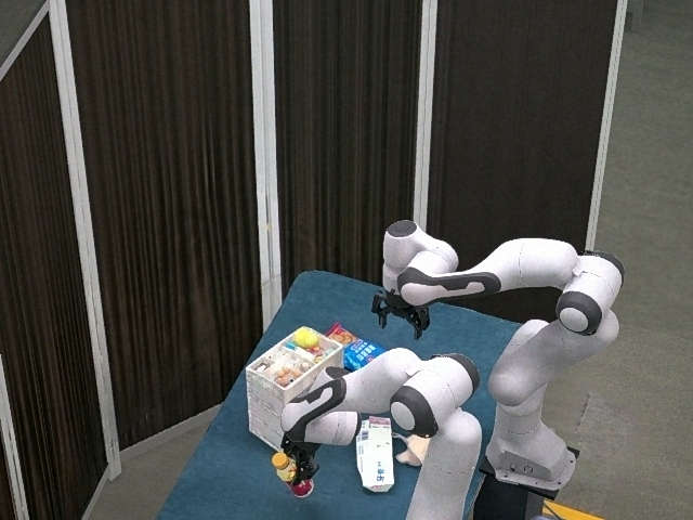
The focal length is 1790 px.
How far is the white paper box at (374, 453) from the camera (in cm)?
452.8
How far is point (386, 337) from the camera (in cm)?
481.1
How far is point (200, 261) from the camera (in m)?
5.08
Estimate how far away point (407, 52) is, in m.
5.09
